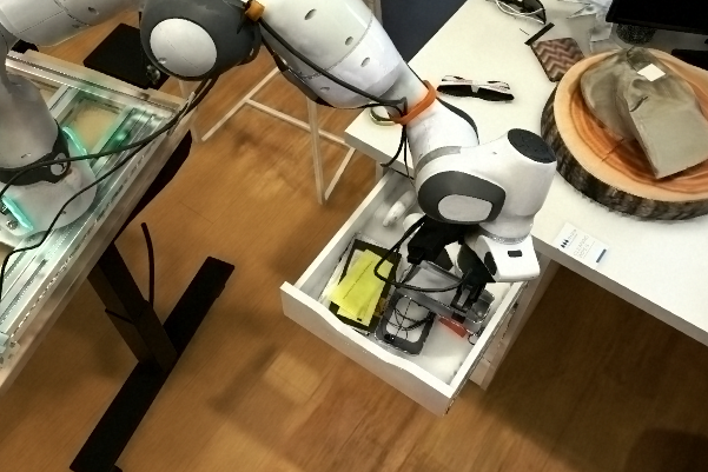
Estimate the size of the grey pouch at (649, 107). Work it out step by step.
Real size ≈ 24.6 cm
Endpoints: (602, 60), (702, 161)
Apparent size = √((702 - 602)² + (161 - 60)²) = 142 px
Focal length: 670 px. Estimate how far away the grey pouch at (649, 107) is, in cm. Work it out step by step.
Distance from the camera = focal length · real size / apparent size = 670 · 24.6 / 142 = 116.1 cm
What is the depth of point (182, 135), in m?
1.263
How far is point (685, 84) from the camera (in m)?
1.124
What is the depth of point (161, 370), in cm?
163.3
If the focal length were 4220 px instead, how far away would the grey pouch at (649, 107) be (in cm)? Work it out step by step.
Distance from the camera = focal length · real size / apparent size = 4220 · 24.6 / 142 = 731.1 cm
